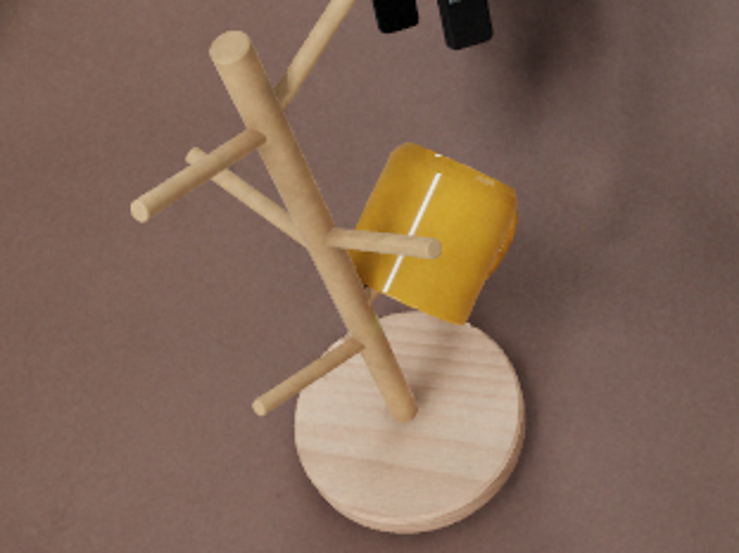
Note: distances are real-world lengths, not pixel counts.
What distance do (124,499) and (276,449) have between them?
101 mm

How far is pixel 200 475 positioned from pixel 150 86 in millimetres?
340

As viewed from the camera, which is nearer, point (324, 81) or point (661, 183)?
point (661, 183)

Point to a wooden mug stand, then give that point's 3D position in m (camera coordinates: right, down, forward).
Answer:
[436, 388], at (0.038, 0.065, 0.701)

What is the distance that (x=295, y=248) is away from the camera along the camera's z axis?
0.806 metres

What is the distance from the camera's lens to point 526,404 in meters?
0.706

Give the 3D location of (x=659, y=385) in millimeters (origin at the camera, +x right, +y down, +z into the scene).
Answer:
(164, 62, 694)

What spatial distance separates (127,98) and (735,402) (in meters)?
0.507

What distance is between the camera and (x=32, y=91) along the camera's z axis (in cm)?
95.4

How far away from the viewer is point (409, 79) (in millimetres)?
862

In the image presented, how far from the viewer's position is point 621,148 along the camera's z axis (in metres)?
0.787

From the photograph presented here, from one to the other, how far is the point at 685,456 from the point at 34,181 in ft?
1.693

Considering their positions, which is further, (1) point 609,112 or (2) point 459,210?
(1) point 609,112

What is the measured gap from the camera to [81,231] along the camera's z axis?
86.0 cm

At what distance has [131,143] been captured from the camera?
0.895 meters

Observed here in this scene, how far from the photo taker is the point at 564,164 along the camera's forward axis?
2.594 ft

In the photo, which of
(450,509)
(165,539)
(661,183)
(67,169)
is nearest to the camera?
(450,509)

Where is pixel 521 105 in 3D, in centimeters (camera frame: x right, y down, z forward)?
(10.4, -11.8, 82.5)
